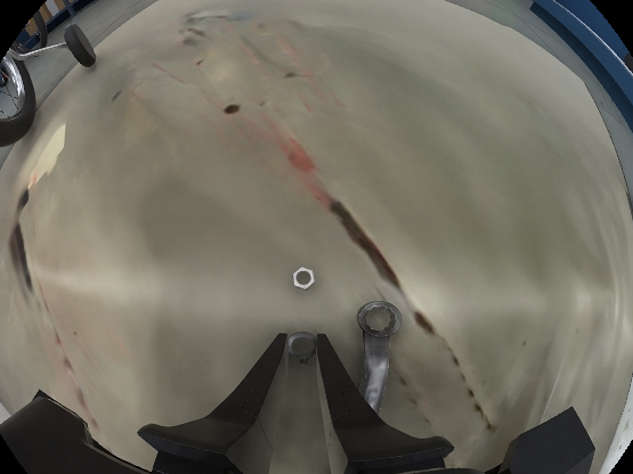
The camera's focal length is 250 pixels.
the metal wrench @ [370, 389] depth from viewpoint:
4 inches
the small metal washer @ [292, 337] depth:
5 inches
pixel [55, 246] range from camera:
6 inches
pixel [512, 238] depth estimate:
6 inches
